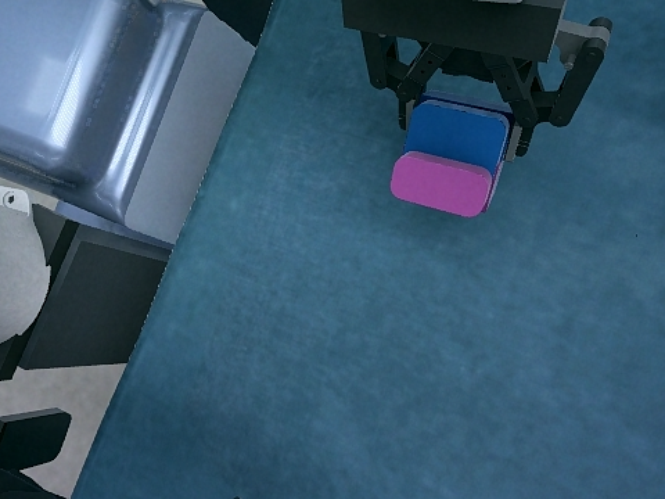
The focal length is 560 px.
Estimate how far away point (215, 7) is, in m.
0.811
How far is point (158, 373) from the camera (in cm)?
50.9
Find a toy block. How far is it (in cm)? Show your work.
Pixel: (441, 136)
Edge pixels: (408, 129), (505, 151)
Apparent size = √((505 - 408)² + (151 - 129)²) = 99 px
Actual size ≈ 6.4 cm
Distance from the camera = focal length × actual size / apparent size = 560 × 6.4 / 99 = 36.2 cm
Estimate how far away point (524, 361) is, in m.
0.424
